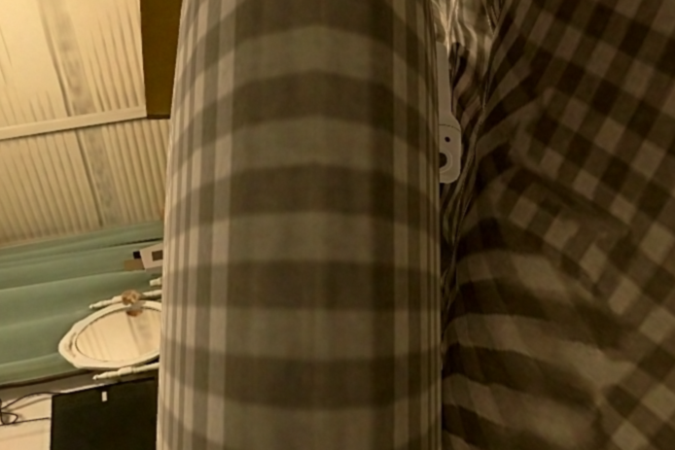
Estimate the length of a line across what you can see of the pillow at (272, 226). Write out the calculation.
True size ~ 8.7 cm
Edge pixels: (164, 226), (439, 226)
Size in the image = 439 - 164 = 275 px
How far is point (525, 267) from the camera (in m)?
0.270
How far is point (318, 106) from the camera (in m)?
0.154
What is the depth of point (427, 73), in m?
0.203
